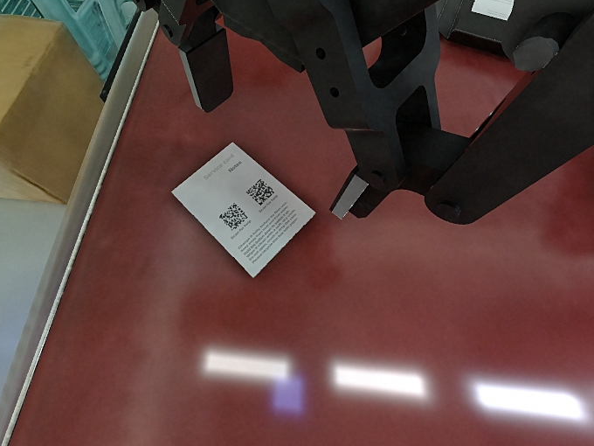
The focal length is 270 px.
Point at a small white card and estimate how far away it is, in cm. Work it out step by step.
Pixel: (226, 205)
Edge pixels: (204, 164), (284, 244)
Size in the image = √((284 - 204)² + (244 - 164)²) = 113 px
True size ≈ 7.0 cm
Depth = focal length × true size / size in the image = 270 × 7.0 / 113 = 16.7 cm
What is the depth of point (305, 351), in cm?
13.1
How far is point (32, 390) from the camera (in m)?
0.128
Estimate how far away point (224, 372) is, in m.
0.129
